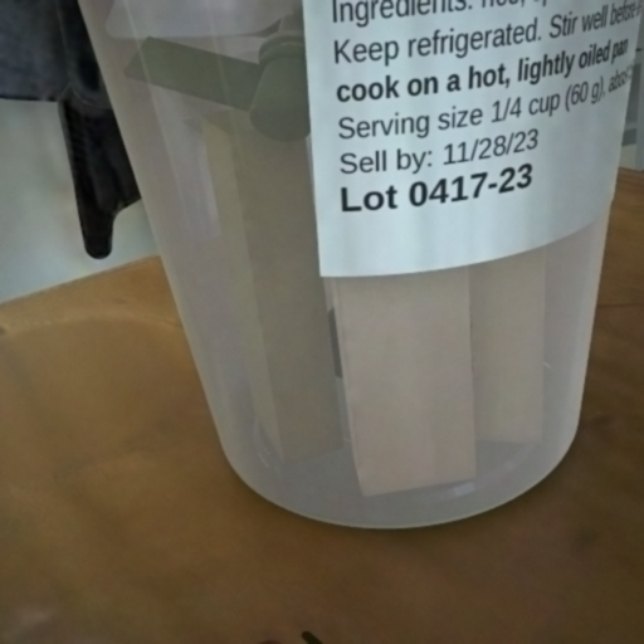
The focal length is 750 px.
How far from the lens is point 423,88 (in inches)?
4.05

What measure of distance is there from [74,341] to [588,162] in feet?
0.581

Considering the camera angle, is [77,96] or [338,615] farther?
[77,96]

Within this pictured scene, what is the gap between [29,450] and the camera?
19.2cm

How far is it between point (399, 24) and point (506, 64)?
1.7cm

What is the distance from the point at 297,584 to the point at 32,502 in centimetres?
7.0

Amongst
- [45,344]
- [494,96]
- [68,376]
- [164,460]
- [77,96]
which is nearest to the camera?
[494,96]

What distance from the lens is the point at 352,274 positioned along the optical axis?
0.118m

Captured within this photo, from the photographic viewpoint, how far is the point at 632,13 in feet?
0.387

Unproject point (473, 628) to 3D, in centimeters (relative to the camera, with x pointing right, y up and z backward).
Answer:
(2.6, -5.2, -12.8)

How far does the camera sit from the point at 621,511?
0.486ft

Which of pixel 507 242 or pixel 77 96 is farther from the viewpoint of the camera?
pixel 77 96

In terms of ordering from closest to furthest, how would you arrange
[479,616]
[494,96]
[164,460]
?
[494,96], [479,616], [164,460]

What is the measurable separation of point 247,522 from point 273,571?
0.016 meters

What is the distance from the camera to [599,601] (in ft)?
0.426

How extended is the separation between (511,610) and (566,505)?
0.030m

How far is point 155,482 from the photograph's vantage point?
0.174 metres

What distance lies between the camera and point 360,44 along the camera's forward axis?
10.0 cm

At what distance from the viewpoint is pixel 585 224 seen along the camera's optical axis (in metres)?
0.129

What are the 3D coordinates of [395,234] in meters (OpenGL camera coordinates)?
(0.011, 0.013, -0.114)

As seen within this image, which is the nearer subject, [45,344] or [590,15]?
[590,15]

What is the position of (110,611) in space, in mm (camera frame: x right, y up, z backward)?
(-40, -54, -141)

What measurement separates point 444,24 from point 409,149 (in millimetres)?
17
